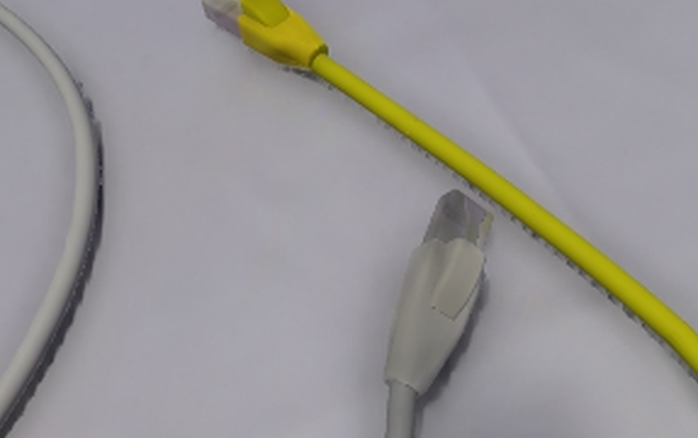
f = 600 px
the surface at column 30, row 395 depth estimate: 12.3 cm
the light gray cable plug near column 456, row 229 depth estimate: 12.3 cm
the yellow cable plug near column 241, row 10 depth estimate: 16.9 cm
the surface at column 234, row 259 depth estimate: 13.7 cm
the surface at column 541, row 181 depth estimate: 14.3 cm
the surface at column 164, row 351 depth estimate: 12.6 cm
